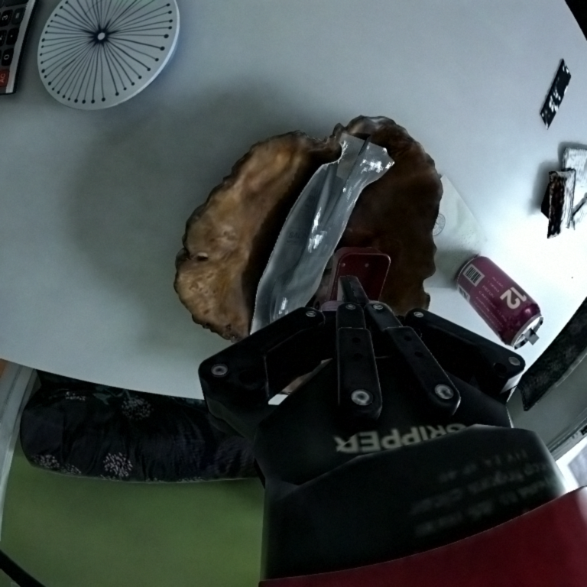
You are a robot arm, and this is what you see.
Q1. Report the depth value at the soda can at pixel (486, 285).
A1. approx. 11.7 inches

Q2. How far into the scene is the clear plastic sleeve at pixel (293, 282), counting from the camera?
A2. approx. 9.6 inches

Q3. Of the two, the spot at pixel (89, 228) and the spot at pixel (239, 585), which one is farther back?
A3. the spot at pixel (239, 585)

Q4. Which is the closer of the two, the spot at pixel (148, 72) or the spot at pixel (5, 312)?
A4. the spot at pixel (148, 72)

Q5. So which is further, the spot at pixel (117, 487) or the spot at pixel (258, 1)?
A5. the spot at pixel (117, 487)

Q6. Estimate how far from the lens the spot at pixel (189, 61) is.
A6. approx. 5.9 inches

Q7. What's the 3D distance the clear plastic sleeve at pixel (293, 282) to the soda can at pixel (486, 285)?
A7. approx. 9.5 inches

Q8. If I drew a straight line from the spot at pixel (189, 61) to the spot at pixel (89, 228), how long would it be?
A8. approx. 6.4 inches

